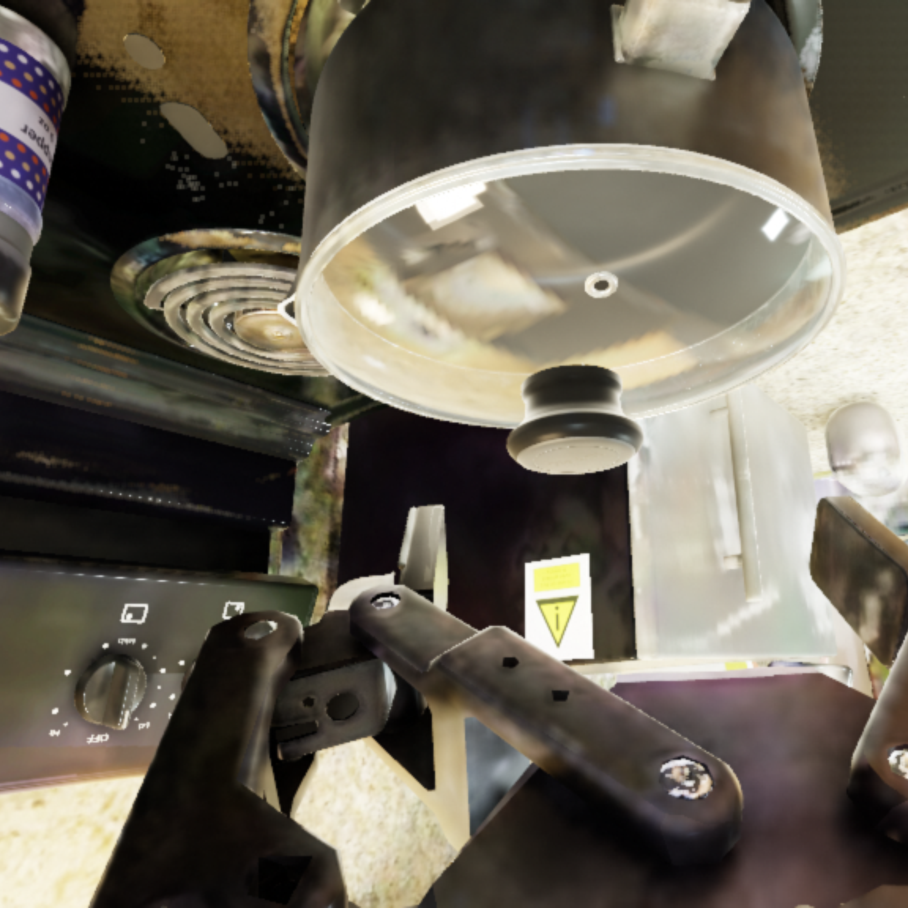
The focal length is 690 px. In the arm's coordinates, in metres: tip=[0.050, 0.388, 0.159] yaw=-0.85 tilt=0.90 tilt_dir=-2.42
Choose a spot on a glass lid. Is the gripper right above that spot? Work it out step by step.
Glass lid: at (721, 281)
Spot straight below the gripper: (599, 242)
Error right in the image ~ 0.042 m
Error up in the image ~ -0.018 m
Image right, in the arm's axes = (cos(yaw), sin(yaw)) = (cos(-0.85), sin(-0.85)) = (0.660, -0.751)
Image up, in the arm's axes = (-sin(yaw), cos(yaw)) = (0.751, 0.660)
Move = error right * image right + error up * image up = 0.042 * (0.660, -0.751) + (-0.018) * (0.751, 0.660) = (0.014, -0.043) m
Goal = tip + move = (0.050, 0.388) + (0.014, -0.043) = (0.064, 0.345) m
Length of the move = sqrt(0.014**2 + (-0.043)**2) = 0.045 m
Lined up (within 0.02 m)? 0.045 >= 0.02, so no
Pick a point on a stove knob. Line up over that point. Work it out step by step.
Stove knob: at (115, 675)
Spot straight below the gripper: (599, 242)
Error right in the image ~ -0.289 m
Error up in the image ~ -0.334 m
Image right, in the arm's axes = (cos(yaw), sin(yaw)) = (cos(-0.85), sin(-0.85)) = (0.660, -0.751)
Image up, in the arm's axes = (-sin(yaw), cos(yaw)) = (0.751, 0.660)
Move = error right * image right + error up * image up = -0.289 * (0.660, -0.751) + (-0.334) * (0.751, 0.660) = (-0.442, -0.003) m
Goal = tip + move = (0.050, 0.388) + (-0.442, -0.003) = (-0.392, 0.385) m
Length of the move = sqrt((-0.442)**2 + (-0.003)**2) = 0.442 m
Lined up to begin with (within 0.02 m)? 0.442 >= 0.02, so no
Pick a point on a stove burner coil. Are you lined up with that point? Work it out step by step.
Stove burner coil: at (267, 339)
Spot straight below the gripper: (599, 242)
Error right in the image ~ -0.179 m
Error up in the image ~ -0.251 m
Image right, in the arm's axes = (cos(yaw), sin(yaw)) = (cos(-0.85), sin(-0.85)) = (0.660, -0.751)
Image up, in the arm's axes = (-sin(yaw), cos(yaw)) = (0.751, 0.660)
Move = error right * image right + error up * image up = -0.179 * (0.660, -0.751) + (-0.251) * (0.751, 0.660) = (-0.307, -0.031) m
Goal = tip + move = (0.050, 0.388) + (-0.307, -0.031) = (-0.257, 0.357) m
Length of the move = sqrt((-0.307)**2 + (-0.031)**2) = 0.309 m
Lined up (within 0.02 m)? 0.309 >= 0.02, so no
